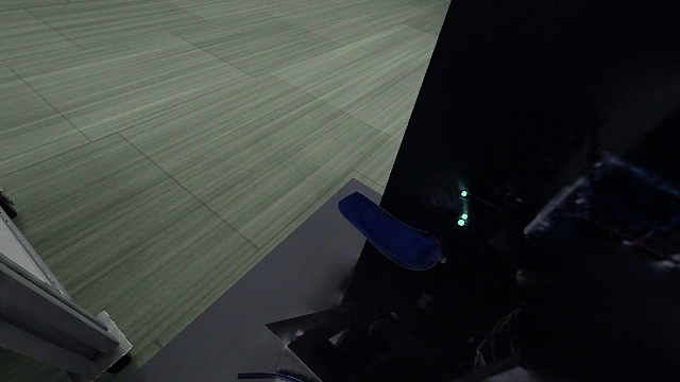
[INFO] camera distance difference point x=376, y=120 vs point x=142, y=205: 0.31 meters
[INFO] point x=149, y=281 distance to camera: 0.46 meters
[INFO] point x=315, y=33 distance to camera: 1.31 meters
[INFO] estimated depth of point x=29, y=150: 0.61 meters
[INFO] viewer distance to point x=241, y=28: 1.25 meters
